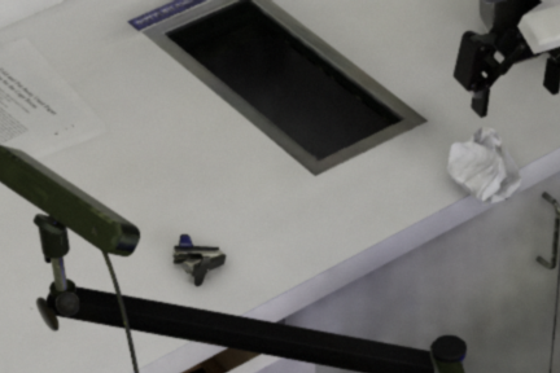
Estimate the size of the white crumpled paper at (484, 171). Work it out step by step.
Physical size ≈ 7.9 cm
Endpoints: (466, 141), (501, 200)
Size in pixels = sqrt((501 - 466)^2 + (200 - 141)^2) = 69 px
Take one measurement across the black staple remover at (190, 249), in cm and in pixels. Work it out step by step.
Physical size ≈ 4.8 cm
Endpoints: (180, 239), (211, 270)
Size in pixels = sqrt((211 - 180)^2 + (270 - 239)^2) = 44 px
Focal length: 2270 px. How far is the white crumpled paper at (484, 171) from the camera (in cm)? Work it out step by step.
Depth = focal length * physical size / size in pixels = 2270 * 7.9 / 69 = 259.9 cm
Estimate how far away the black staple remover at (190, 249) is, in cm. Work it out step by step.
Depth = focal length * physical size / size in pixels = 2270 * 4.8 / 44 = 247.6 cm
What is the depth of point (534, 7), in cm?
230.7
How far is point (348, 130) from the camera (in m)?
3.00
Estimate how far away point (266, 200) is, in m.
2.55
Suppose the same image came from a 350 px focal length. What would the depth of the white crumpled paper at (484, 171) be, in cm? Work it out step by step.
Depth = focal length * physical size / size in pixels = 350 * 7.9 / 69 = 40.1 cm
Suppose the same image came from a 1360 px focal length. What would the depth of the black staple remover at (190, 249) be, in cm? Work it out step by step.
Depth = focal length * physical size / size in pixels = 1360 * 4.8 / 44 = 148.4 cm
